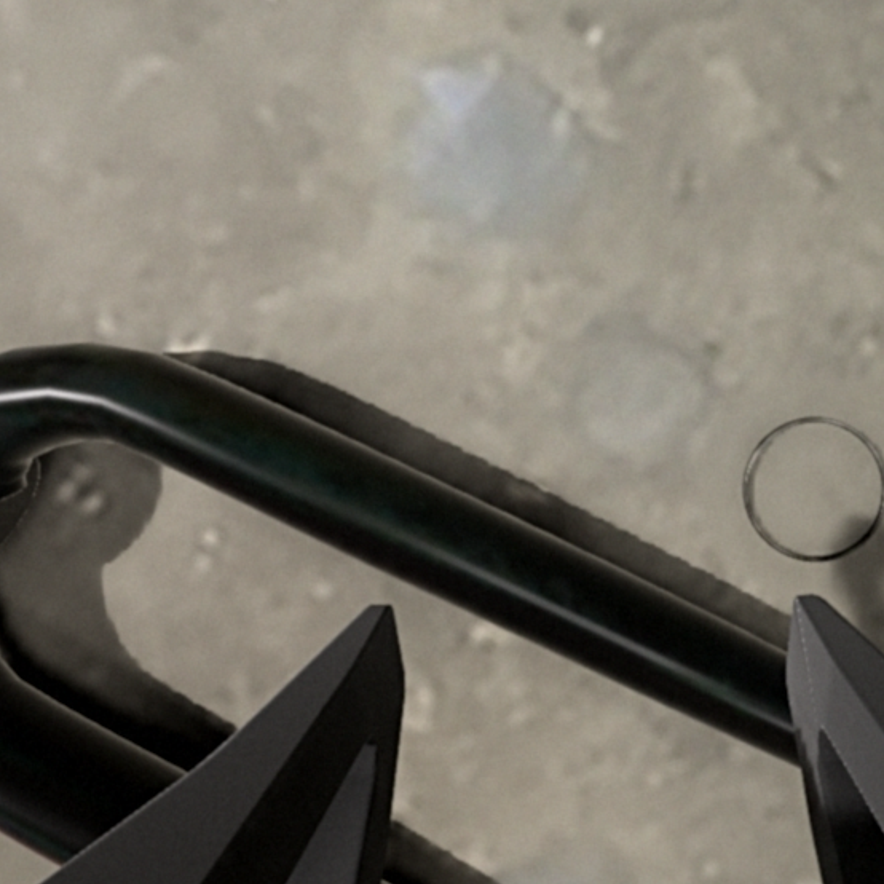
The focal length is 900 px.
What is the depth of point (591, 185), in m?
0.231
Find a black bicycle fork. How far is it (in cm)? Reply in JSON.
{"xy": [262, 444], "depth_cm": 19.2}
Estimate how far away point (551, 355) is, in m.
0.231
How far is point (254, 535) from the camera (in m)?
0.231
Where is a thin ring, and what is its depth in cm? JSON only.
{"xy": [872, 532], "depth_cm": 22.8}
